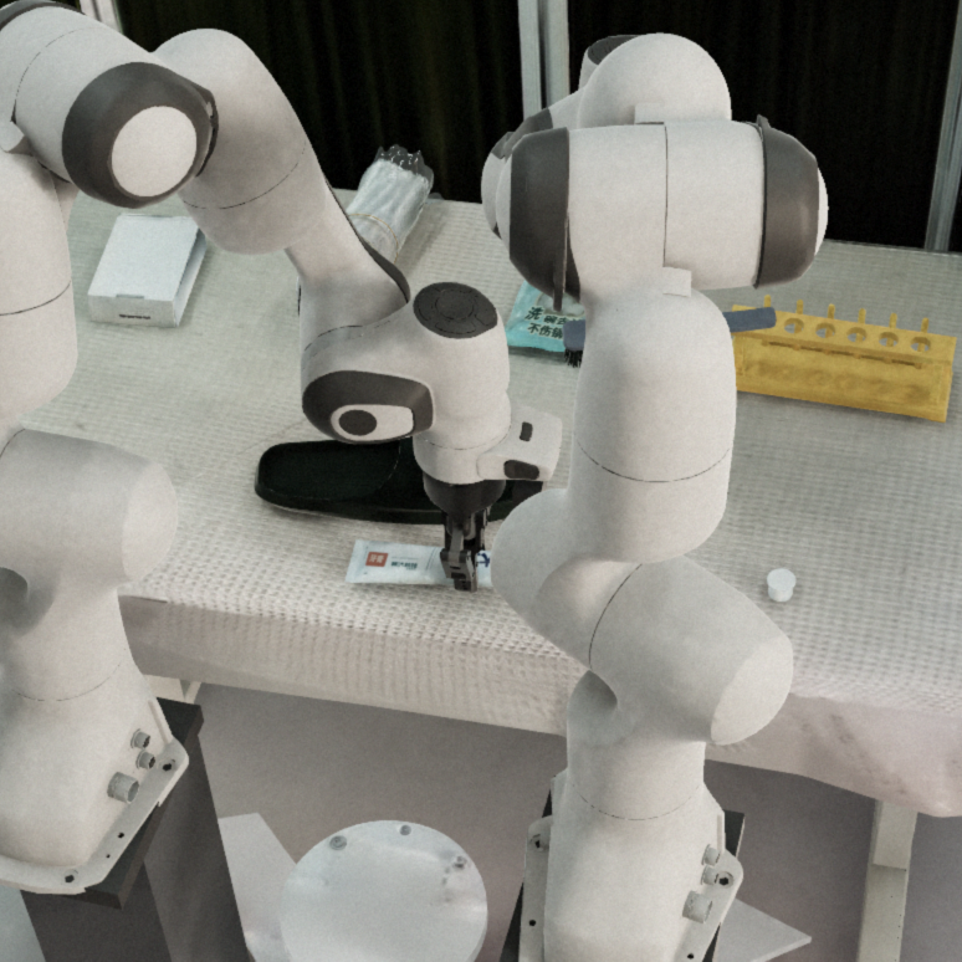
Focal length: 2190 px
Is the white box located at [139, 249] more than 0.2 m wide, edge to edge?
No.
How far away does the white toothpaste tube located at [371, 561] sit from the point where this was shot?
Depth: 2.10 m.
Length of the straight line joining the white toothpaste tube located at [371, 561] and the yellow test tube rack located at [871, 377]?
That's roughly 0.56 m.
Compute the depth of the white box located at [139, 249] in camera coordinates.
2.38 m or so.
